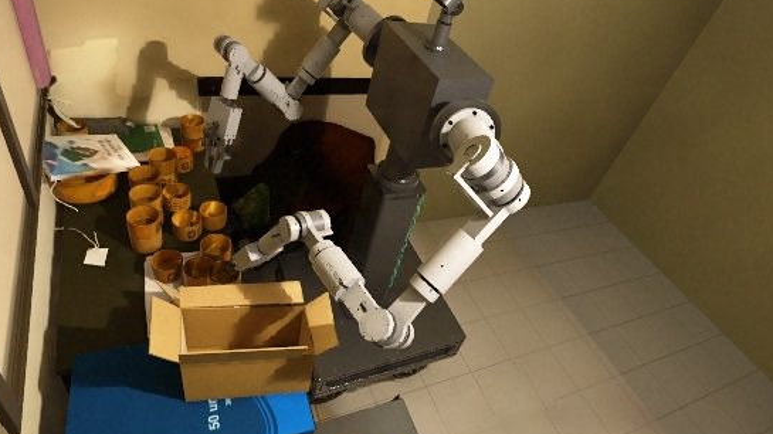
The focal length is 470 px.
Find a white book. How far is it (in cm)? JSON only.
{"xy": [109, 156], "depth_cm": 149.7}
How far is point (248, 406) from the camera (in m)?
1.079
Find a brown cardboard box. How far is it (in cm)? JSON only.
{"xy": [243, 334], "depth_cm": 114.8}
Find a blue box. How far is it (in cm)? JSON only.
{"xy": [115, 406], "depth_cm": 101.1}
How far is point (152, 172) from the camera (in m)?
1.502
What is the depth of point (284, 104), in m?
1.522
